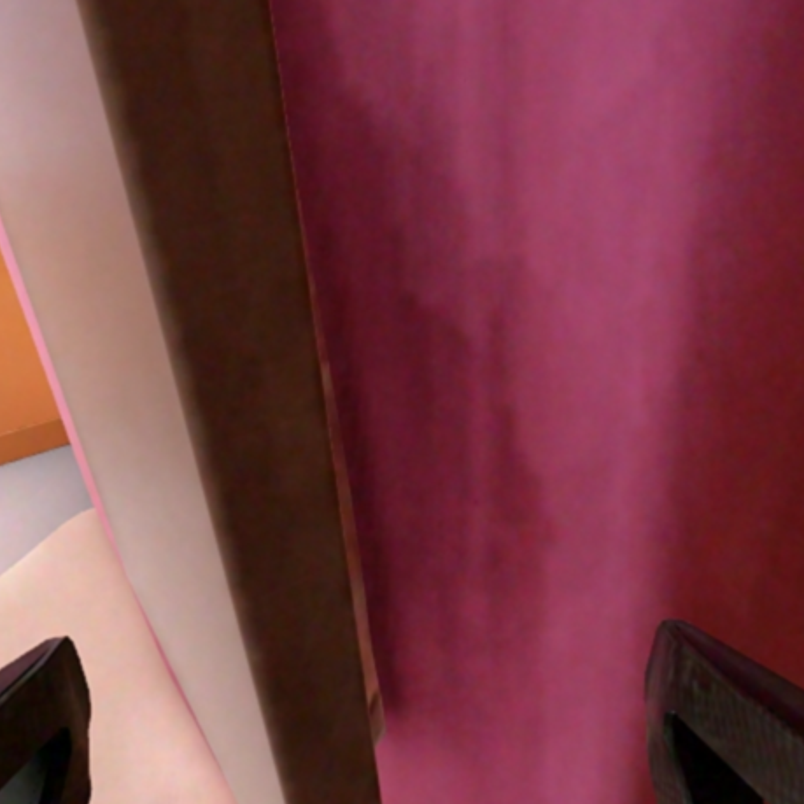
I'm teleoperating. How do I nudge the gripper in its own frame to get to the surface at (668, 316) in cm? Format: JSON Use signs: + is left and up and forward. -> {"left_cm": -6.3, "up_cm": 3.0, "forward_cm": 6.4}
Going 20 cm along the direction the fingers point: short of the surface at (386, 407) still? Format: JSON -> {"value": false}
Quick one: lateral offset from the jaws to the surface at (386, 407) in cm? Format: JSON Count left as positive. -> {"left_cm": -0.7}
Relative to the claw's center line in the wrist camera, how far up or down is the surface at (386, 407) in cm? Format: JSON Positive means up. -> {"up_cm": 0.6}
